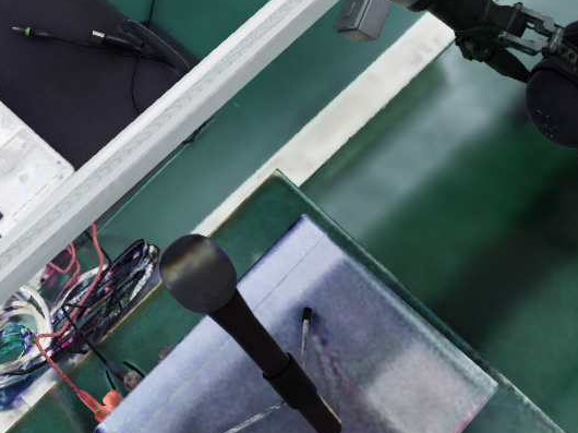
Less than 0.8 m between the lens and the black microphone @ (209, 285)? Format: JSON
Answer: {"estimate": false}
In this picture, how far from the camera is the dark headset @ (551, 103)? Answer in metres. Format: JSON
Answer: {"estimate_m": 1.7}
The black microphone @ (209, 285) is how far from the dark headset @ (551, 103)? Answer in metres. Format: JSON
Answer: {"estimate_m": 0.5}
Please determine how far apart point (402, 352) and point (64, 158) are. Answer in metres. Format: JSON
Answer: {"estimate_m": 0.4}
